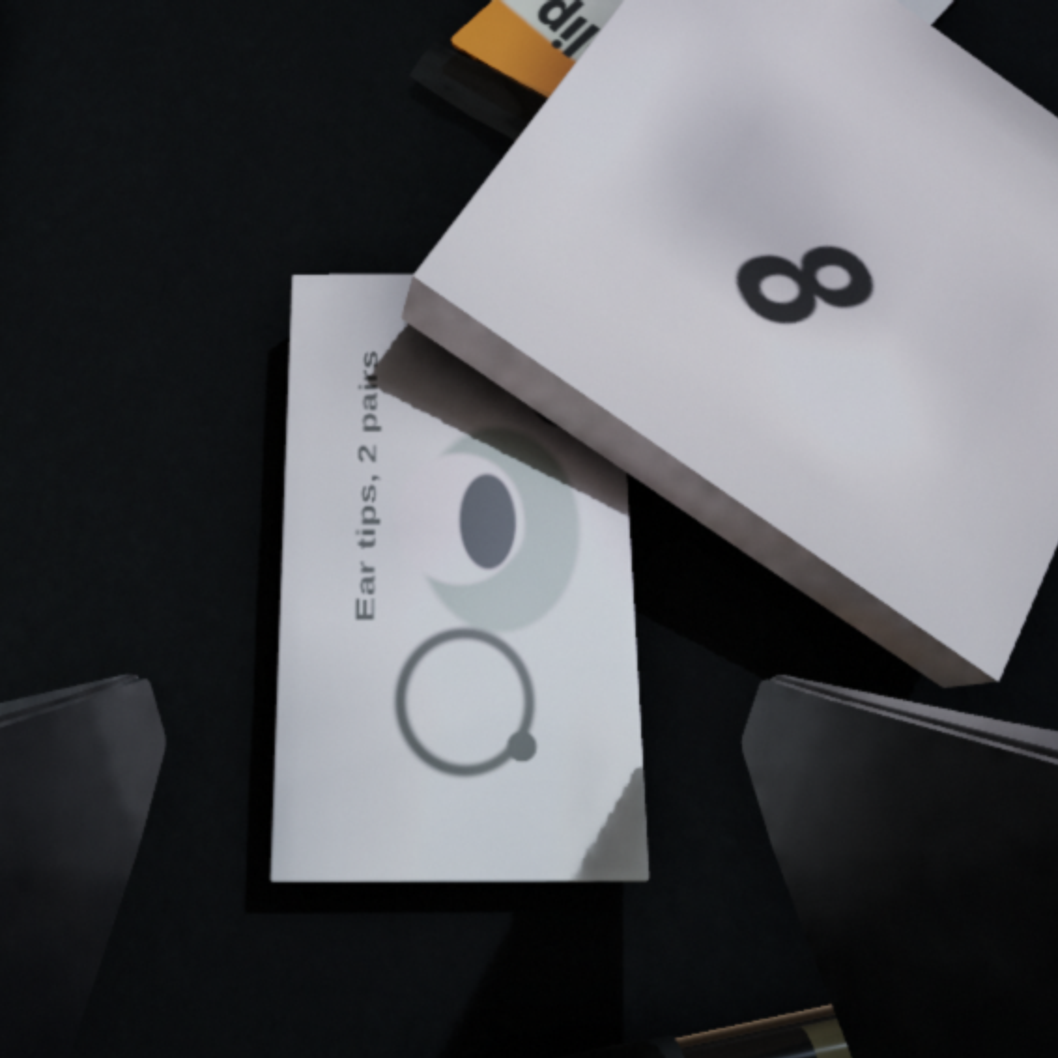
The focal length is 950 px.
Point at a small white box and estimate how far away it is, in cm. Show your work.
Location: (522, 741)
Edges: (280, 578), (631, 578)
Apparent size = 631 - 280 = 351 px
True size ~ 4.9 cm
Distance from the camera = focal length * true size / apparent size = 950 * 4.9 / 351 = 13.3 cm
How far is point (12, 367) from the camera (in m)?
0.16
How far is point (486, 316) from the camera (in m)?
0.12
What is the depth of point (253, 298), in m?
0.16
